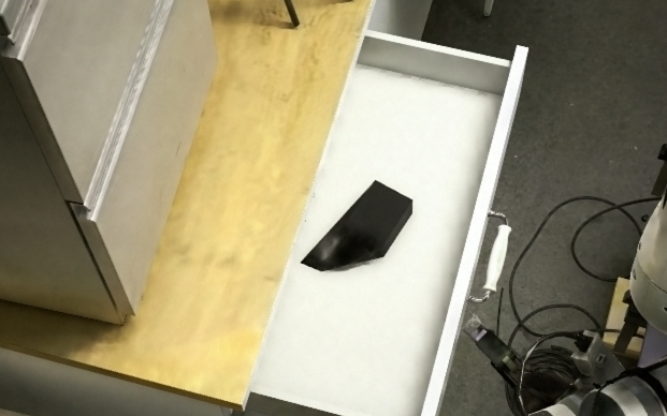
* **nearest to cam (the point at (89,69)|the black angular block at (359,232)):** The point at (89,69).
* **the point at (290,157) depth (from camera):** 1.75 m.
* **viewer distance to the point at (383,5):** 2.14 m.
